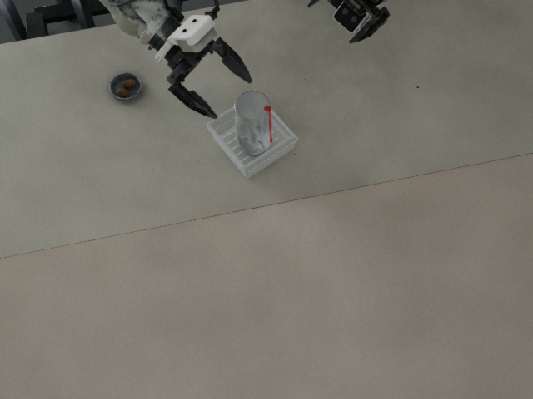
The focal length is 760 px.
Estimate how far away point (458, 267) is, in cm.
105.2
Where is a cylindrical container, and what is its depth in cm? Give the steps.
Position in the image: (261, 126)
Endpoints: (235, 124), (272, 122)
Size in pixels = √((272 - 235)² + (124 - 122)²) = 37 px
Actual size ≈ 5.2 cm
Distance = focal length · actual size / size in pixels = 760 · 5.2 / 37 = 106.8 cm
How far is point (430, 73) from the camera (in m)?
1.207
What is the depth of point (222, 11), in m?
1.278
